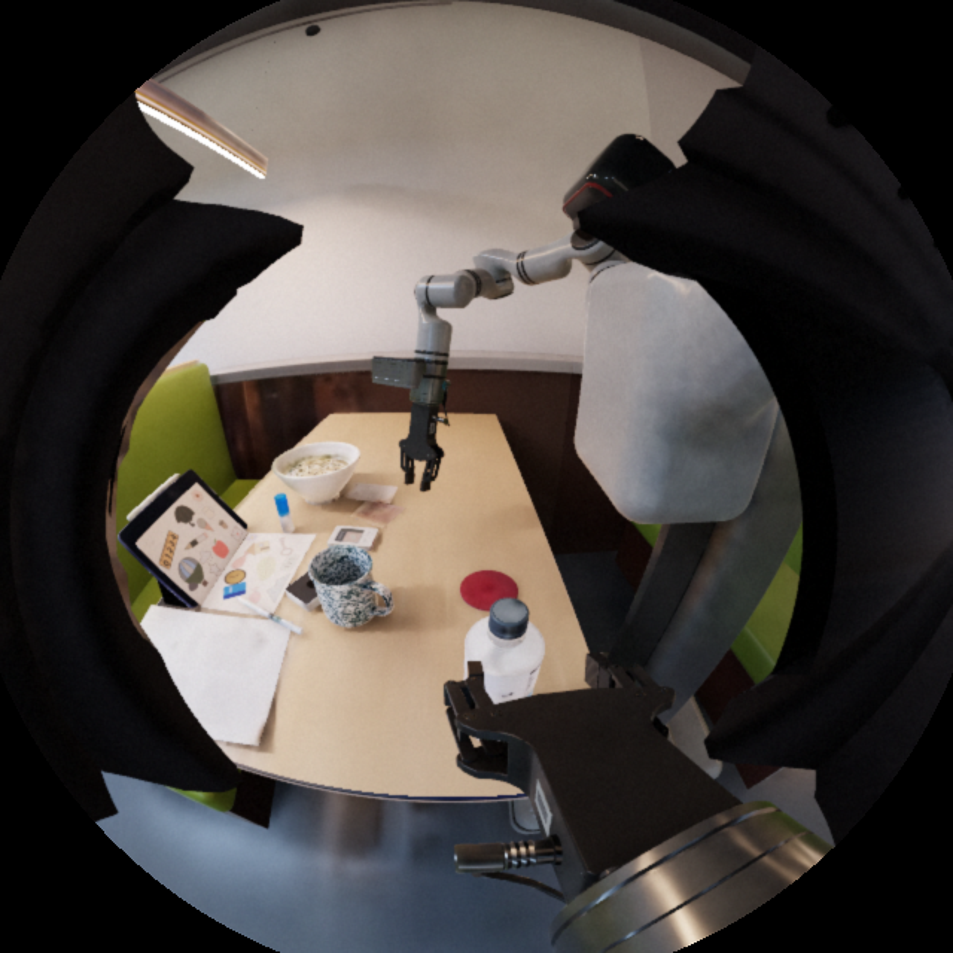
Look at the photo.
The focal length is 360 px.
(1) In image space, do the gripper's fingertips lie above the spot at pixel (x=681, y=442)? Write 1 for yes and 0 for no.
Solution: 0.
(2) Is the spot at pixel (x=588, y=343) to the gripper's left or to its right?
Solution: Right, no doubt.
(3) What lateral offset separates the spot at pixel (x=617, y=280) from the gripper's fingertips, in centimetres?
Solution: Around 11.3 cm to the right.
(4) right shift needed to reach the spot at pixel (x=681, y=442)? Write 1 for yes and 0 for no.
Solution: 1
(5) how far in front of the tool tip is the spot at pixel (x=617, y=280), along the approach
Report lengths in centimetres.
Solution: About 6.6 cm.
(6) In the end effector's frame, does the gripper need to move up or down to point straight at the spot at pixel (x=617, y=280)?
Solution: The gripper should go up.
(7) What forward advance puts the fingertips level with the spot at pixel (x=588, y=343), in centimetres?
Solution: Something like 16.0 cm.
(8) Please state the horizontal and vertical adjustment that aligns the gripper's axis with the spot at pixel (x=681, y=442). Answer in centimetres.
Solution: Shift 14.9 cm to the right and 15.4 cm up.
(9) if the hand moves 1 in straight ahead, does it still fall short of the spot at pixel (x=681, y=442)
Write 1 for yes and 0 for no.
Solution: 1
